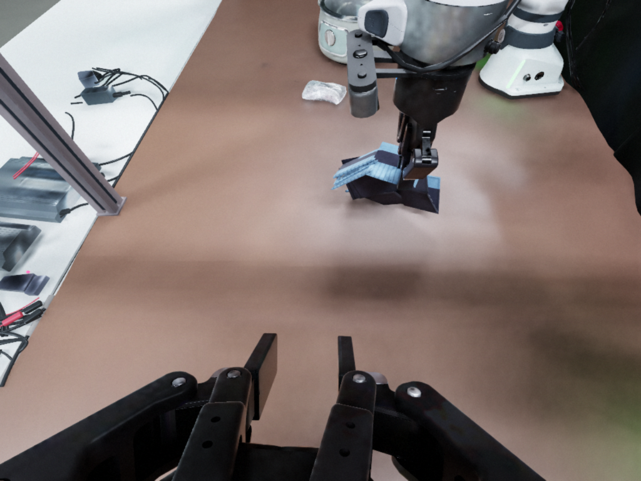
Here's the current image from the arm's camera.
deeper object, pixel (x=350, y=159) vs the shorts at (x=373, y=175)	pixel (x=350, y=159)
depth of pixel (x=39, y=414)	48 cm
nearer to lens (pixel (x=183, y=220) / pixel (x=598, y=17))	pixel (x=183, y=220)
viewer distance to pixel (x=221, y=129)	85 cm
